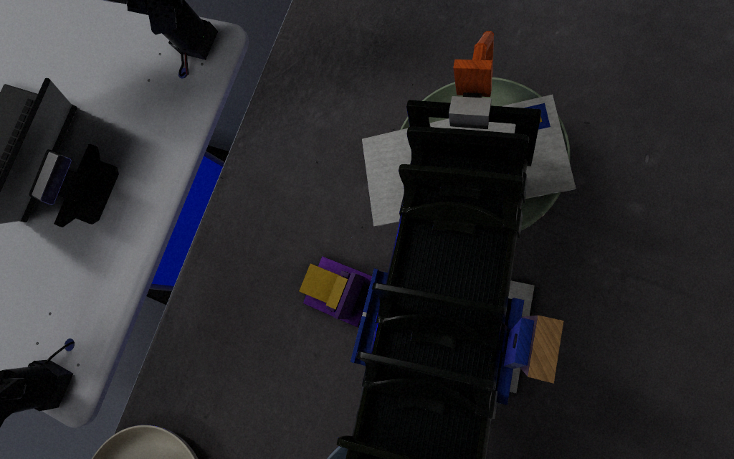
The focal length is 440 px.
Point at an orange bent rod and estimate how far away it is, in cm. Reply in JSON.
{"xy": [474, 72], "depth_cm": 36.2}
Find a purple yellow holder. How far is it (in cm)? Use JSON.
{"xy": [348, 284], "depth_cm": 54.9}
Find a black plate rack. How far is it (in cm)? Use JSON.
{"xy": [426, 337], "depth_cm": 39.6}
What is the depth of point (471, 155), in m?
0.445
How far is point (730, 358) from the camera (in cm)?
48.9
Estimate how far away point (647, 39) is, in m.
0.578
